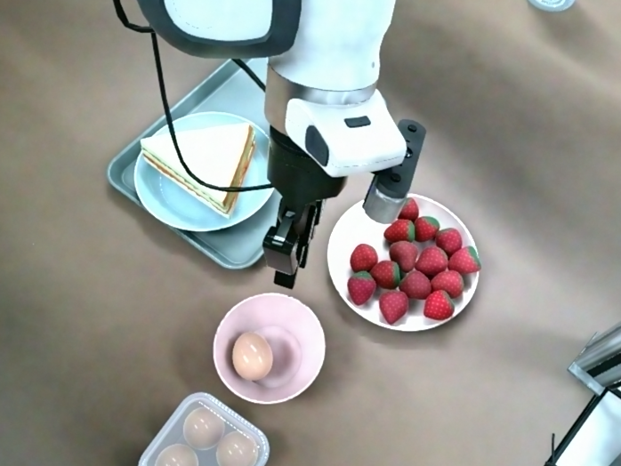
Which object, the spot at pixel (443, 18) or the strawberry at (366, 260), has more distance to the camera?
Answer: The spot at pixel (443, 18).
Is the separation between the egg at (254, 364) and the camera under 1000 millimetres? (yes/no)
Answer: Yes.
Which is closer to the camera if you compare the spot at pixel (113, 55) and the spot at pixel (96, 439)?
Answer: The spot at pixel (96, 439).
Relative to the camera, is the spot at pixel (23, 128) nearer than the spot at pixel (448, 418)? (yes/no)
Answer: No.
